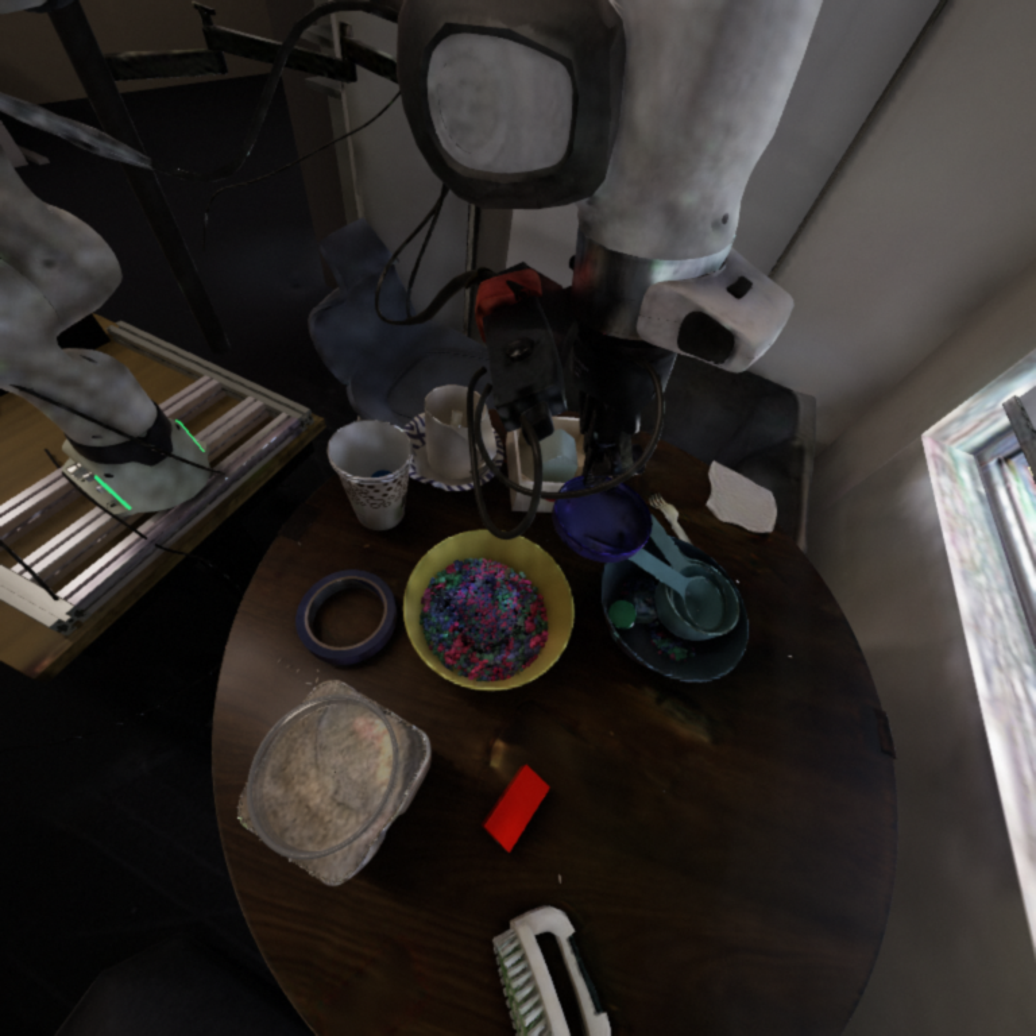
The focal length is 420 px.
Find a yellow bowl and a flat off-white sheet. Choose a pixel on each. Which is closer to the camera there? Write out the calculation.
Yellow bowl: at (462, 545), depth ≈ 47.7 cm
Flat off-white sheet: at (738, 498), depth ≈ 66.5 cm
Compare the depths: 47.7 < 66.5
Answer: yellow bowl
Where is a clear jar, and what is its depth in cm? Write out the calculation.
Position in the image: (340, 816)
Edge pixels: (264, 737), (393, 820)
Span in pixels = √((393 - 264)² + (820 - 737)²) = 153 px
True span ≈ 10.0 cm
Depth = focal length · true span / span in pixels = 420 · 10.0 / 153 = 27.5 cm
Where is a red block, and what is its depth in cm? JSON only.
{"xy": [503, 819], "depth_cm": 35.9}
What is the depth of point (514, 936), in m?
0.322
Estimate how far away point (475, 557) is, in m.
0.493
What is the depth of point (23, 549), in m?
0.672
